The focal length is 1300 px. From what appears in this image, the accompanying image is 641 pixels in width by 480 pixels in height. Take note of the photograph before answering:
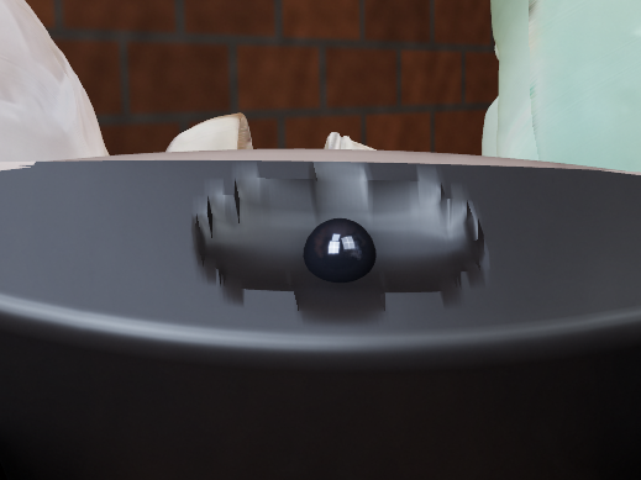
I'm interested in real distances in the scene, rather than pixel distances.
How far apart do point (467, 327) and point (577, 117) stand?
0.388 m

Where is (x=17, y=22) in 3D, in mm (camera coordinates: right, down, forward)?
(-86, -61, 379)

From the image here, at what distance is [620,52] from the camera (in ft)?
1.430

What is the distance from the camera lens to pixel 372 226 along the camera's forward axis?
7.6 cm

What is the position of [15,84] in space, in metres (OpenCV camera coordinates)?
(-0.082, -0.042, 0.358)

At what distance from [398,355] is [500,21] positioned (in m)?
0.453

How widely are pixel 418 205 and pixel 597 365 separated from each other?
1.4cm

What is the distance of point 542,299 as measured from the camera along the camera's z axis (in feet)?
0.238

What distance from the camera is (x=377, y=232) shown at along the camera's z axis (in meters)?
0.076

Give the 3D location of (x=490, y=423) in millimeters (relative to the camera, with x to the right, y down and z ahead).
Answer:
(10, 11, 77)

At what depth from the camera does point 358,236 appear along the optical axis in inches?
2.92

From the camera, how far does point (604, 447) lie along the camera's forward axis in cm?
8.2

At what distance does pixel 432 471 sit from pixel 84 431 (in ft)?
0.072

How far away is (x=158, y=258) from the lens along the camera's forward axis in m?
0.074

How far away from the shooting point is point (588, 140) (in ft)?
1.459

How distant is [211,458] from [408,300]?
1.8cm

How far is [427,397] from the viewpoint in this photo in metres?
0.074
